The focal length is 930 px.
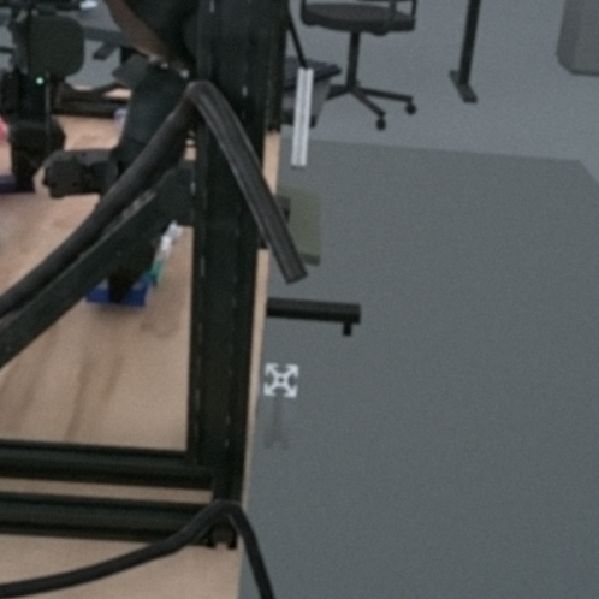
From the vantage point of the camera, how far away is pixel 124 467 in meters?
0.629

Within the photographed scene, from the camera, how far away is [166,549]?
527 mm

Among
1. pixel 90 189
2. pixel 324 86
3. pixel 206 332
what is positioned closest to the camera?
pixel 206 332

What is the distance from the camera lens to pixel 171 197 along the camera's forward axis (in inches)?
21.31

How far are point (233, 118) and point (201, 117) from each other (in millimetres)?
39

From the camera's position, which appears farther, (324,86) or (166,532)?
(324,86)

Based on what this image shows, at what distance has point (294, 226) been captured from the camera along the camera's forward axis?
2.044m

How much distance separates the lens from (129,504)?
0.591m

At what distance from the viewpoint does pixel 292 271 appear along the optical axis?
0.474 m

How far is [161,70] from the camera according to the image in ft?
2.502

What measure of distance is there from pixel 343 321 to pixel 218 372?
1.784 m

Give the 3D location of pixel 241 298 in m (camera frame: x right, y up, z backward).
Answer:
(-0.036, 0.001, -0.578)

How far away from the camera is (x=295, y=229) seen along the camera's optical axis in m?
2.032

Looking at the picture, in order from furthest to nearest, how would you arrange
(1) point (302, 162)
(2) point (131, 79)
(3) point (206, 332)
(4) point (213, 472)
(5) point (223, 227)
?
(1) point (302, 162)
(2) point (131, 79)
(4) point (213, 472)
(3) point (206, 332)
(5) point (223, 227)

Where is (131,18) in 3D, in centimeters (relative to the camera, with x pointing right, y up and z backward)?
(-13.2, 22.0, -72.3)

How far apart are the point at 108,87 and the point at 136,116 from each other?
653 millimetres

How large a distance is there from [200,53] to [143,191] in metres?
0.299

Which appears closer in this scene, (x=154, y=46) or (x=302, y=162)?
(x=154, y=46)

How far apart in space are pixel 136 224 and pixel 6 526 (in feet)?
0.671

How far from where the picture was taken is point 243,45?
504 mm

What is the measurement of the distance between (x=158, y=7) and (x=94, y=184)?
6.39 inches

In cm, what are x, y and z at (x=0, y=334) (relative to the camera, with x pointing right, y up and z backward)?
(-18.5, -2.2, -58.3)

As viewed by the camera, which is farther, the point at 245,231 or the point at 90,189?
the point at 90,189
